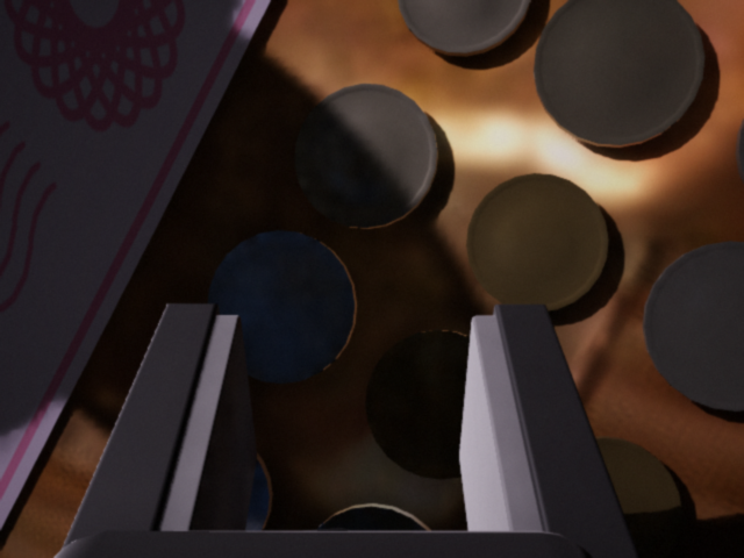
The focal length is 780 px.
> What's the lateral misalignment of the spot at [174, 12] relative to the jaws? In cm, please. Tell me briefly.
Estimate: 3.4 cm to the left.
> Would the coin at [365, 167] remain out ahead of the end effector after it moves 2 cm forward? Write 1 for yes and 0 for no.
1
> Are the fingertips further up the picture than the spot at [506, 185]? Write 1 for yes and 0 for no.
0.
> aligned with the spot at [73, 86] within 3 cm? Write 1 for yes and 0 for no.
0
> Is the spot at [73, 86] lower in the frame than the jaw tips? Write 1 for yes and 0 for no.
0.
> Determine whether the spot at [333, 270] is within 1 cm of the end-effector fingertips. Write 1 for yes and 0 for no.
0
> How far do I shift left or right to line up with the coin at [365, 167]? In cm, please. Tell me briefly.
Just about 0.1 cm to the right.
